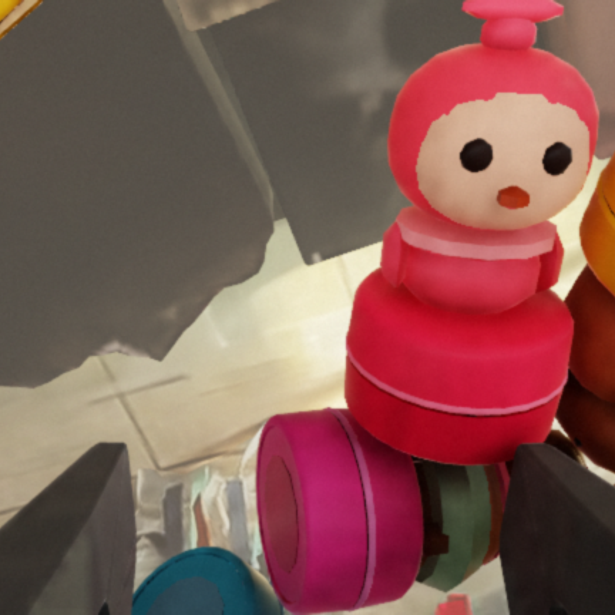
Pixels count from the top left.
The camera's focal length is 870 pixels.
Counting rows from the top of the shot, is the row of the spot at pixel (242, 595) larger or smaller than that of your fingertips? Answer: larger
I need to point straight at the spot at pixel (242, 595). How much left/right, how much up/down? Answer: 8mm left; 25mm down
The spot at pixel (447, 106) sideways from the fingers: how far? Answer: 10mm right
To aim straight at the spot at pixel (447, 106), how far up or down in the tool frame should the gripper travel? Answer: 37mm up
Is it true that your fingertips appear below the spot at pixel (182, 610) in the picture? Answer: no
